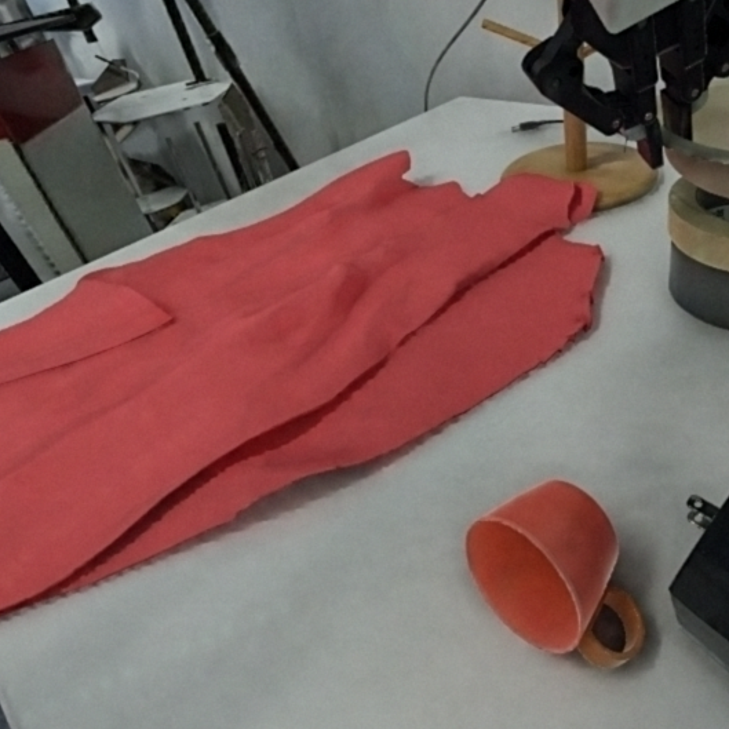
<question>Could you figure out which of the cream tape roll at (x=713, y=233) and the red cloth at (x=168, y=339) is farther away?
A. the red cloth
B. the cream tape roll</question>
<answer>A</answer>
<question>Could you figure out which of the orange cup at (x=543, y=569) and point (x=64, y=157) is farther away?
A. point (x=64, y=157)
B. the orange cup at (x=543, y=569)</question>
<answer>A</answer>
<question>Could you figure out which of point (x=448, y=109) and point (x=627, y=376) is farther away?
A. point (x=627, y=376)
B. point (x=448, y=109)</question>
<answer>B</answer>
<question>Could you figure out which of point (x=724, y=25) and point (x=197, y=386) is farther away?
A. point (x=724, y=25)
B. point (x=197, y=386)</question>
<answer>B</answer>
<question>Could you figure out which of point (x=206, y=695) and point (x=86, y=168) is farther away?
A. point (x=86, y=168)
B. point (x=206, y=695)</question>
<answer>A</answer>
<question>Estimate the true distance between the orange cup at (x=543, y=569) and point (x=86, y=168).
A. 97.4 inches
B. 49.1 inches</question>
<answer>B</answer>
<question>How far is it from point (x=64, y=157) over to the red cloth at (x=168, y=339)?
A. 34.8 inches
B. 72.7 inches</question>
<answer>A</answer>
